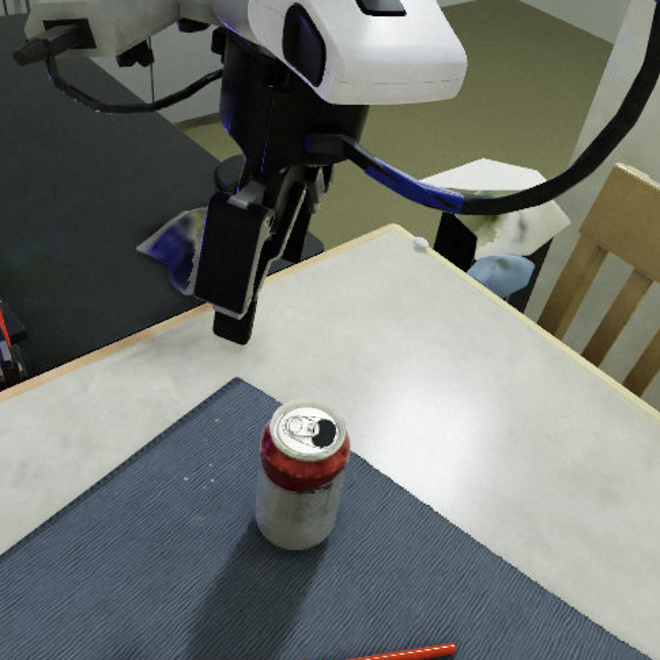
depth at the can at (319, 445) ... 49.0 cm
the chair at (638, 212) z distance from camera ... 78.8 cm
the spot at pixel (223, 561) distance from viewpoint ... 54.8 cm
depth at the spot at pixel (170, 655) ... 49.4 cm
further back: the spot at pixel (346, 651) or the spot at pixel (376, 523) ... the spot at pixel (376, 523)
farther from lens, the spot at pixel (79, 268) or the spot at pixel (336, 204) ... the spot at pixel (336, 204)
